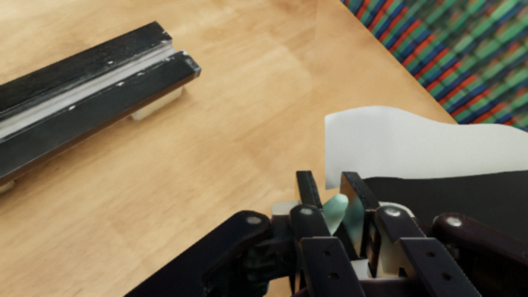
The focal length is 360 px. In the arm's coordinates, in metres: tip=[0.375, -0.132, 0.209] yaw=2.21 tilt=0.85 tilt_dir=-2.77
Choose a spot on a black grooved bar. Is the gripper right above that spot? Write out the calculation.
Black grooved bar: at (46, 115)
Spot straight below the gripper: (228, 262)
Gap right in the image ≈ -0.162 m
Gap up in the image ≈ 0.091 m
Image right, in the arm's axes = (cos(yaw), sin(yaw)) = (cos(2.21), sin(2.21)) = (-0.597, 0.803)
Image up, in the arm's axes = (-sin(yaw), cos(yaw)) = (-0.803, -0.597)
Move = gap right * image right + gap up * image up = -0.162 * (-0.597, 0.803) + 0.091 * (-0.803, -0.597) = (0.024, -0.184) m
New position = tip + move = (0.375, -0.132) + (0.024, -0.184) = (0.399, -0.316) m
Length of the move = sqrt(0.024^2 + (-0.184)^2) = 0.186 m
Lined up (within 0.02 m)? 0.186 >= 0.02, so no
